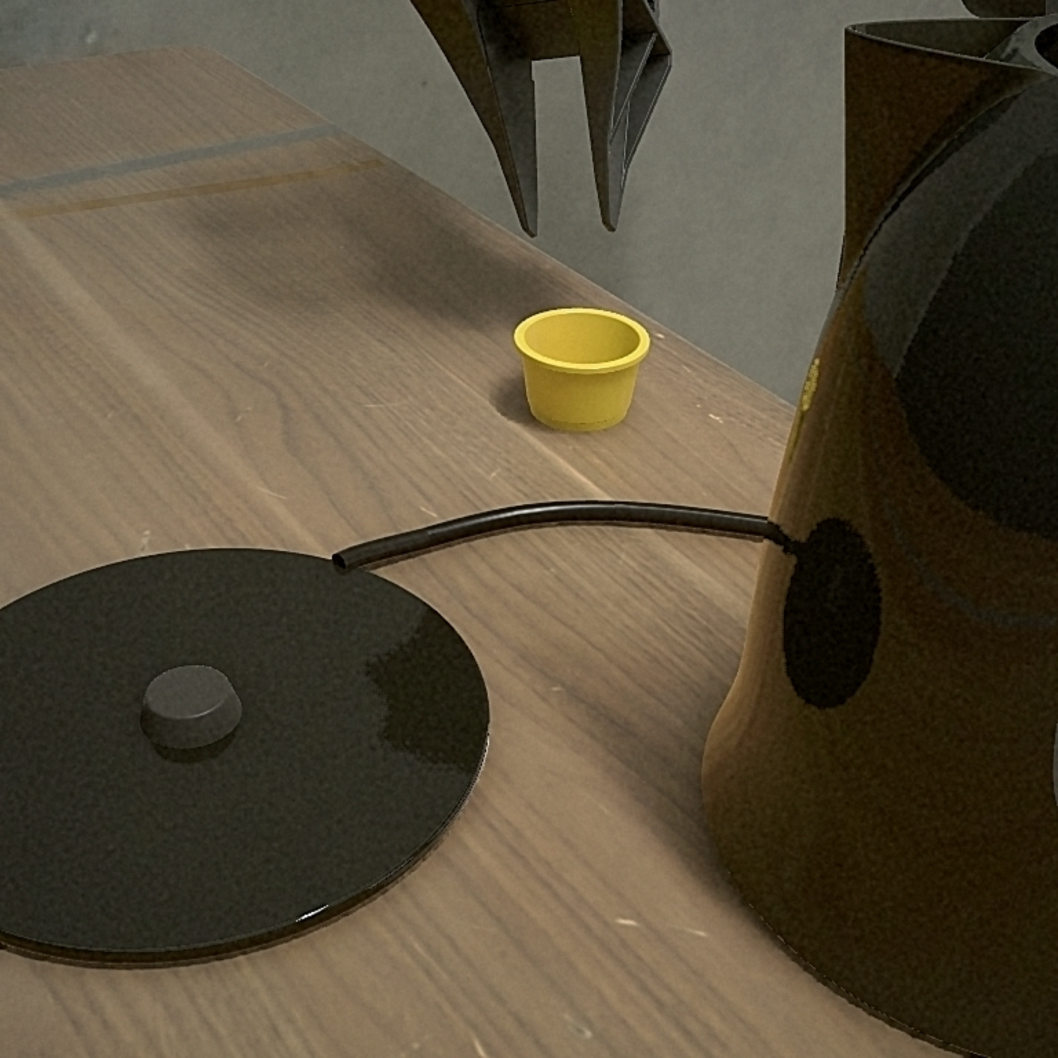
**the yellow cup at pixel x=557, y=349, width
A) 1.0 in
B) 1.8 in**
B

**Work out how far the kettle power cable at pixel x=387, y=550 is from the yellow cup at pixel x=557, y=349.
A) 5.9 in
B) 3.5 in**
A

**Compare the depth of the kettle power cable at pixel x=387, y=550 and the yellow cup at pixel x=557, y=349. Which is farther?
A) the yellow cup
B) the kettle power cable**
A

